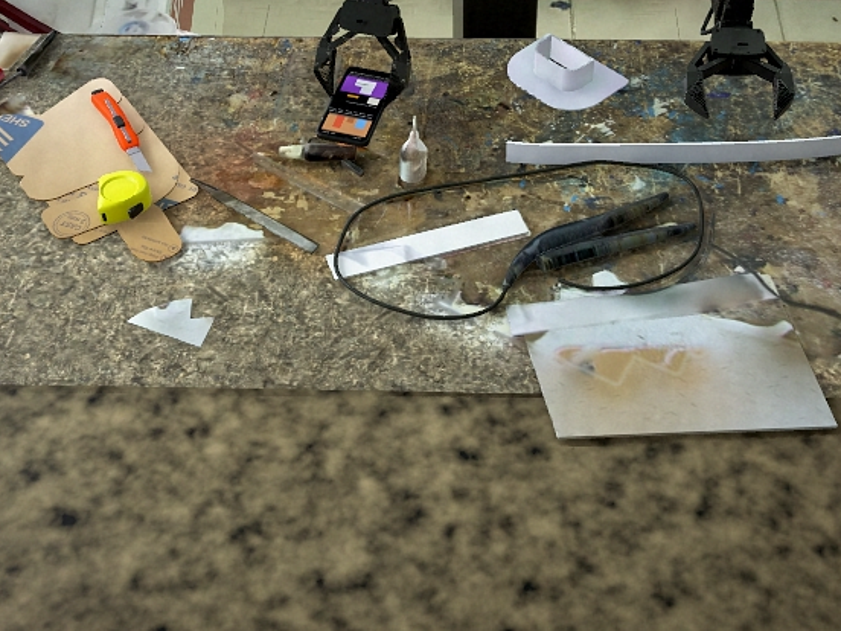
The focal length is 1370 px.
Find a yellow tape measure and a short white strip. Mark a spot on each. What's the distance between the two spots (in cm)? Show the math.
Yellow tape measure: at (131, 198), depth ≈ 200.1 cm
Short white strip: at (369, 262), depth ≈ 196.5 cm
Gap across the image ≈ 36.2 cm
Depth gap = 200.1 - 196.5 = 3.6 cm
Straight-line distance = sqrt(gap across the image^2 + depth gap^2) = sqrt(36.2^2 + 3.6^2) = 36.4 cm
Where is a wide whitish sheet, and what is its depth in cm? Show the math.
Position in the image: (596, 395)
Opposite edges: (544, 396), (810, 365)
Apparent size = sqrt((810 - 544)^2 + (396 - 365)^2) = 268 px
Physical size ≈ 36.0 cm
Depth = focal length * physical size / apparent size = 1370 * 36.0 / 268 = 184.0 cm
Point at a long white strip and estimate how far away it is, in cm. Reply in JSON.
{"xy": [829, 148], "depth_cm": 210.7}
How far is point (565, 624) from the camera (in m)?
1.581
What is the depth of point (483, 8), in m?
2.675
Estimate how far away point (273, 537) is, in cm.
166.3
